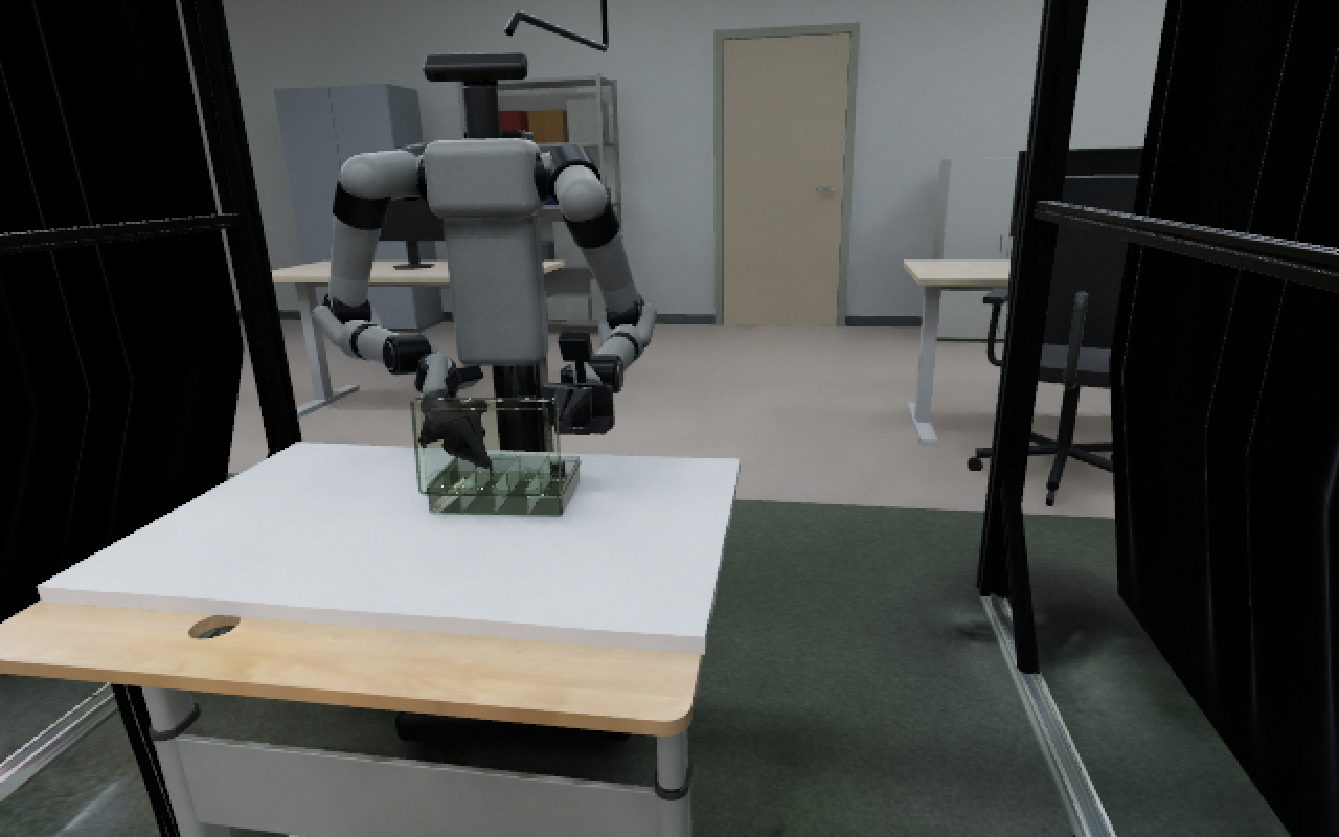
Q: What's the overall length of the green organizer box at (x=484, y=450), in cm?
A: ~24.6 centimeters
